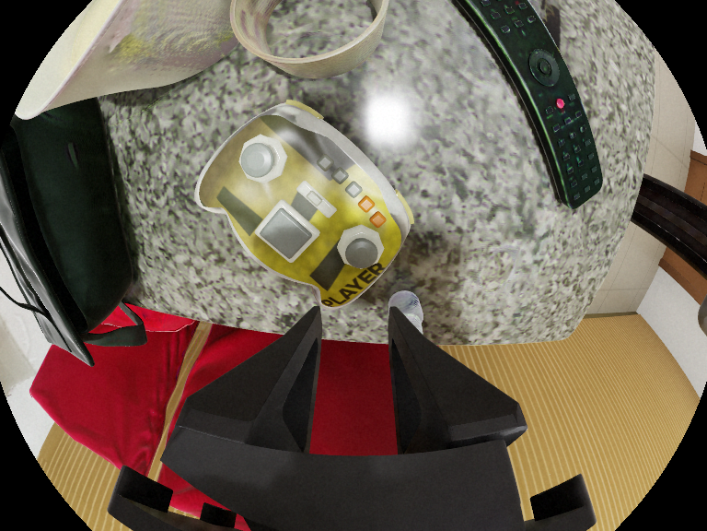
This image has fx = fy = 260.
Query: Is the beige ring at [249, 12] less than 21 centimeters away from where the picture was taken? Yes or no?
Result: yes
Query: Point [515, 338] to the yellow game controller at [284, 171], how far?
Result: 29.6 centimeters
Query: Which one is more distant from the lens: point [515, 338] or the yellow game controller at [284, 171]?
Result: point [515, 338]
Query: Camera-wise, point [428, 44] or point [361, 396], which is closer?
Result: point [428, 44]
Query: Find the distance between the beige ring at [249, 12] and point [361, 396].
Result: 38.0 centimeters
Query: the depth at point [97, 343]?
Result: 17.5 centimeters
